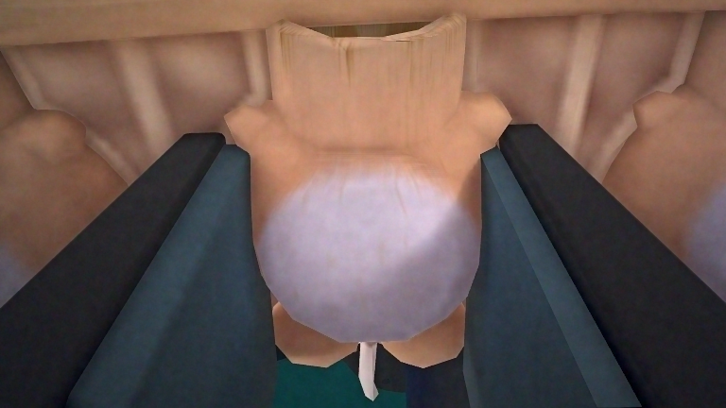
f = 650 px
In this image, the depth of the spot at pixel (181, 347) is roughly 3.9 cm.
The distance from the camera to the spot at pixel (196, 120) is 6.3 cm.
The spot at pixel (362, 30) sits 6.4 cm from the camera.
